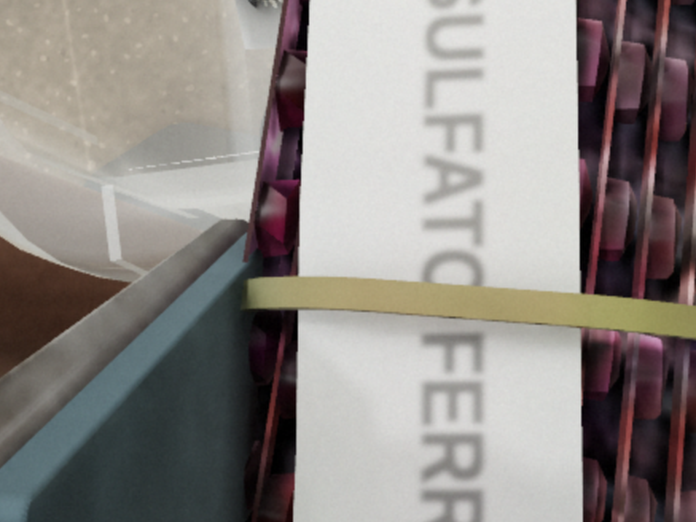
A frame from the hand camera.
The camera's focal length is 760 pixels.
Roughly how far is the spot at pixel (x=314, y=459) from the spot at pixel (x=523, y=427) in the actual scene, in inches? Leave out the unit.
0.7
what depth is the spot at pixel (x=378, y=8) at
[inches] Leave out the unit.
2.7
How far is the spot at pixel (x=378, y=8) away from the spot at pixel (x=682, y=325), in inches? Leave out the unit.
1.5
